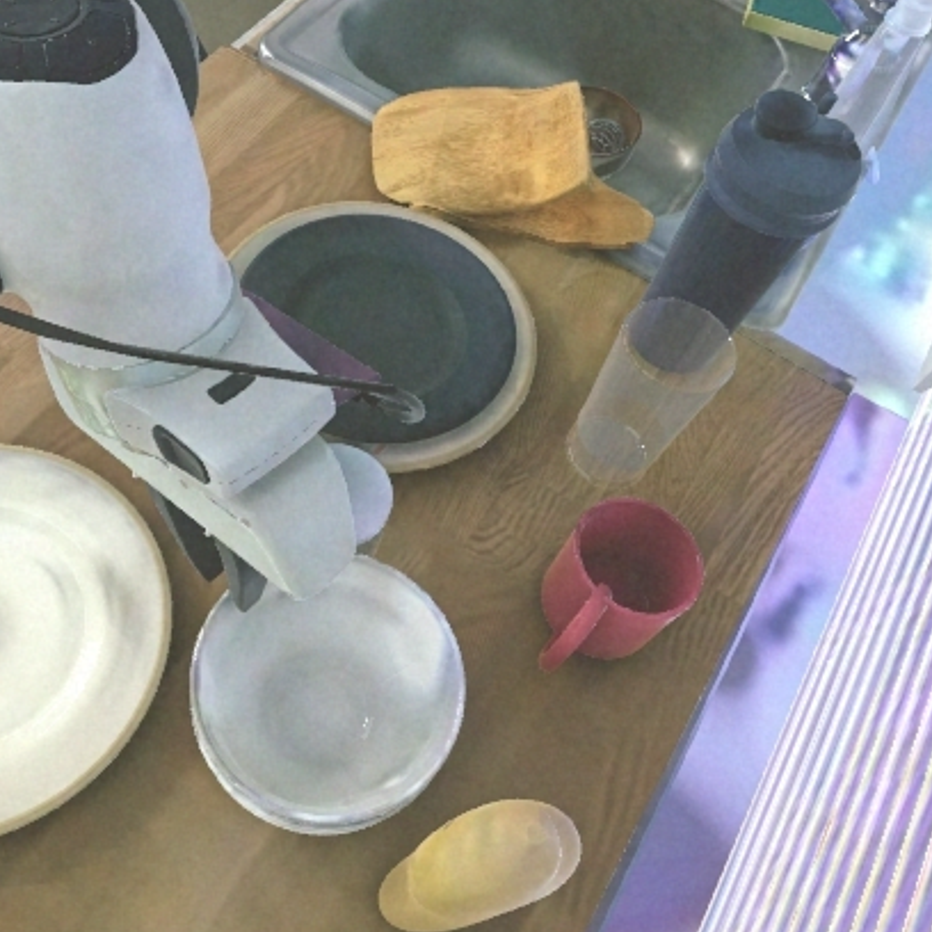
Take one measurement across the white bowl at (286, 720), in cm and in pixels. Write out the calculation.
Physical size ≈ 15.2 cm
Edge pixels: (199, 733), (461, 657)
Size in pixels = √((461 - 199)² + (733 - 657)²) = 273 px
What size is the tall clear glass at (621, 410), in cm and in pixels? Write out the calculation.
Physical size ≈ 15.2 cm
Edge pixels: (573, 465), (710, 310)
Size in pixels = √((710 - 573)² + (465 - 310)²) = 207 px
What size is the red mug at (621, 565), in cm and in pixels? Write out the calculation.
Physical size ≈ 10.5 cm
Edge pixels: (621, 497), (621, 657)
Size in pixels = 657 - 497 = 160 px
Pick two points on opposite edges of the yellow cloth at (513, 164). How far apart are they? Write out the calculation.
Physical size ≈ 12.4 cm
Edge pixels: (513, 89), (513, 235)
Size in pixels = 235 - 89 = 146 px
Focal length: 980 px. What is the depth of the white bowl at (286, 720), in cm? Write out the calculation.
Distance from the camera = focal length × physical size / size in pixels = 980 × 15.2 / 273 = 54.6 cm
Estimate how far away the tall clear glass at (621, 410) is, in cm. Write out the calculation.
Distance from the camera = focal length × physical size / size in pixels = 980 × 15.2 / 207 = 72.0 cm
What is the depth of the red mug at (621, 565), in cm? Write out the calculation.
Distance from the camera = focal length × physical size / size in pixels = 980 × 10.5 / 160 = 64.3 cm
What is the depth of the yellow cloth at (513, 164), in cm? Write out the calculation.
Distance from the camera = focal length × physical size / size in pixels = 980 × 12.4 / 146 = 83.2 cm
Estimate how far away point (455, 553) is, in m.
0.69
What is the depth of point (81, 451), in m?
0.71
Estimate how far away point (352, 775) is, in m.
0.57
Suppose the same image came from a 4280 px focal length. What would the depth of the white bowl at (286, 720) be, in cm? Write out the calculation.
Distance from the camera = focal length × physical size / size in pixels = 4280 × 15.2 / 273 = 238.3 cm
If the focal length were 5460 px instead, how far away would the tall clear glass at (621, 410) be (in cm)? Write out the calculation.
Distance from the camera = focal length × physical size / size in pixels = 5460 × 15.2 / 207 = 400.9 cm
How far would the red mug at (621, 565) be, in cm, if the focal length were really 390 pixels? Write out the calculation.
Distance from the camera = focal length × physical size / size in pixels = 390 × 10.5 / 160 = 25.6 cm
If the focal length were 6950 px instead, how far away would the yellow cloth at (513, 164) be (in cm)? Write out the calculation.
Distance from the camera = focal length × physical size / size in pixels = 6950 × 12.4 / 146 = 590.3 cm
